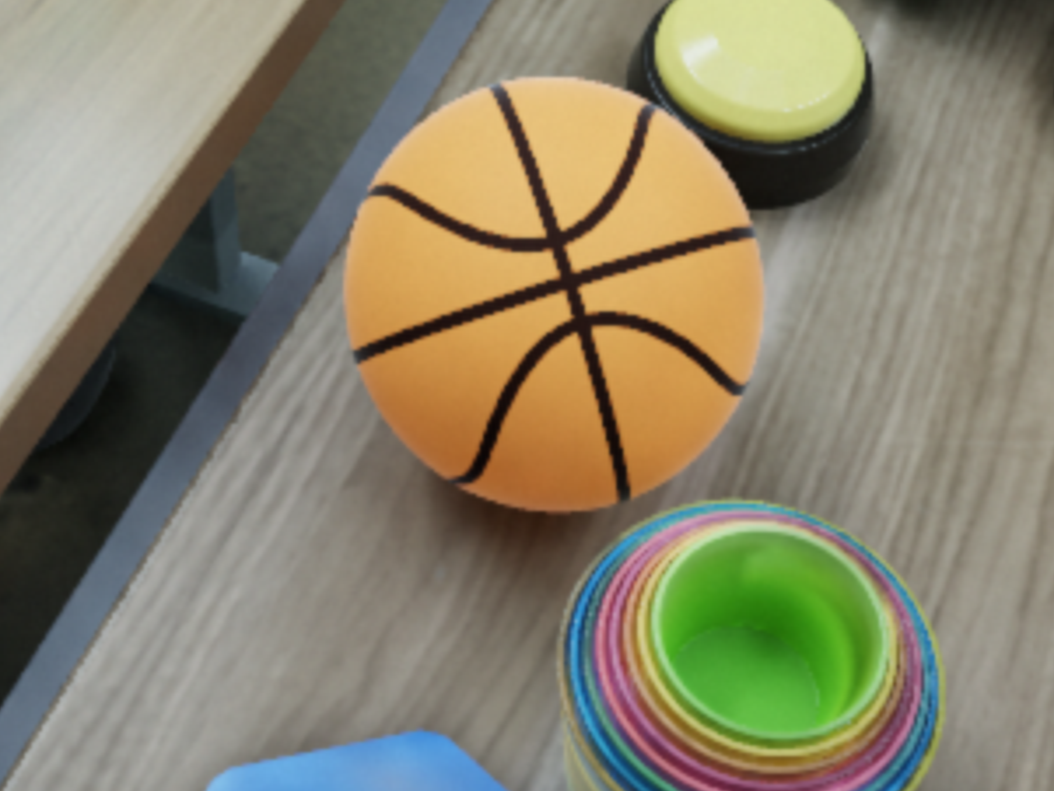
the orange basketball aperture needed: 106 millimeters
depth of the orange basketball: 420 millimeters
